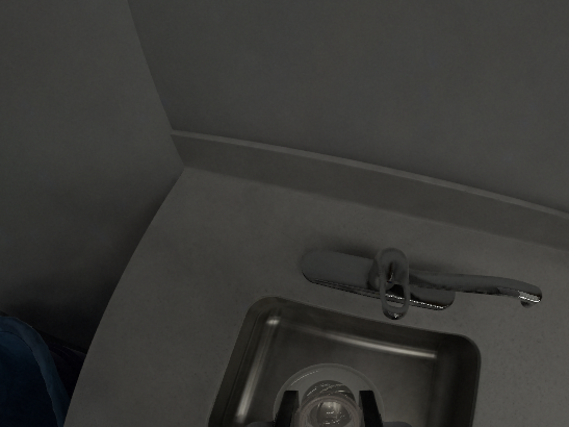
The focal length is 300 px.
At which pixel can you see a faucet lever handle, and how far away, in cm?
(391, 265), 35.6 cm

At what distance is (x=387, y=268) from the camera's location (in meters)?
0.353

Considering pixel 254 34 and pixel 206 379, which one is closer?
pixel 254 34

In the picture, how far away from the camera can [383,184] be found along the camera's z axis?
1.543 feet

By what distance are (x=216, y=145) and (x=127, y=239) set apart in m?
0.403

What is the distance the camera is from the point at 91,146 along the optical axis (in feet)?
1.632

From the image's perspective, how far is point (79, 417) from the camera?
1.154ft

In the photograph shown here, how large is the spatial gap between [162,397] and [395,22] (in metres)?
0.596

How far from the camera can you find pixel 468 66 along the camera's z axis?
0.268 m

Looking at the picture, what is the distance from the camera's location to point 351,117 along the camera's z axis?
40.0cm

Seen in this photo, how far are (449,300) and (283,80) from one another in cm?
41.8

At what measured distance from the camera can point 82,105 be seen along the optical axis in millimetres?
431

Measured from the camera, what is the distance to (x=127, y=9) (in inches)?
13.81

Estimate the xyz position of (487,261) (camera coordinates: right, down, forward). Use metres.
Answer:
(0.358, 0.091, 0.437)

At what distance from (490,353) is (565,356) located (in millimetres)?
171

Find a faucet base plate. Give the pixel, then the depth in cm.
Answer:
(336,273), 45.0 cm

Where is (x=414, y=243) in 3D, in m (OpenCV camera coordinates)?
(0.225, 0.053, 0.480)

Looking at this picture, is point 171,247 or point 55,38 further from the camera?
point 171,247

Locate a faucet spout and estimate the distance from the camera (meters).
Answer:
[467, 285], 0.317 meters

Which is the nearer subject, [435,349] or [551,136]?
[551,136]
